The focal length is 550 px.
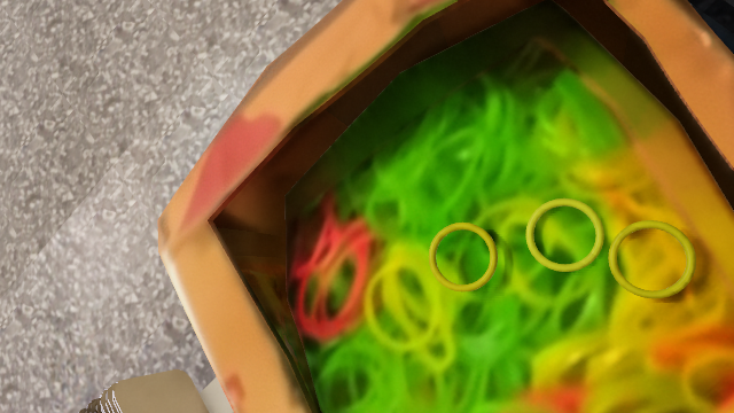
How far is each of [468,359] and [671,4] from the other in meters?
0.102

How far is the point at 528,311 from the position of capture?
5.66 inches

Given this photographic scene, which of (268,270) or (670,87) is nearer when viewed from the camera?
(670,87)

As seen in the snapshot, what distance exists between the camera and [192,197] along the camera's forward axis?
0.546 feet

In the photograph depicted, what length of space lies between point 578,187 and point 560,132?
15 millimetres

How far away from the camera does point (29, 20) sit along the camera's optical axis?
1.344 meters

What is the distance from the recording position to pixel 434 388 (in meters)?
0.156

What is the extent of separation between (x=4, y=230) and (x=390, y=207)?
140.8 centimetres

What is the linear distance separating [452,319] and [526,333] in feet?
0.070

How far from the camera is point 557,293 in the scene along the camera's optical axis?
0.460 feet

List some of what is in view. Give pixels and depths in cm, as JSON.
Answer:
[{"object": "yellow ring", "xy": [482, 279], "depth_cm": 14.6}]

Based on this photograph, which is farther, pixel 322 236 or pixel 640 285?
pixel 322 236

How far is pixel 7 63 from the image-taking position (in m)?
1.353

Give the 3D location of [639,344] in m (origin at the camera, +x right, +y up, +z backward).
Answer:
(0.065, -0.033, -0.131)

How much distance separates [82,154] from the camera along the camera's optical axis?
3.990 feet

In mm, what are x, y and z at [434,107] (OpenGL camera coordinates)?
(19, 29, -159)

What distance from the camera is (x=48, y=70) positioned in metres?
1.293

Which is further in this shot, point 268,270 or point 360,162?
point 268,270
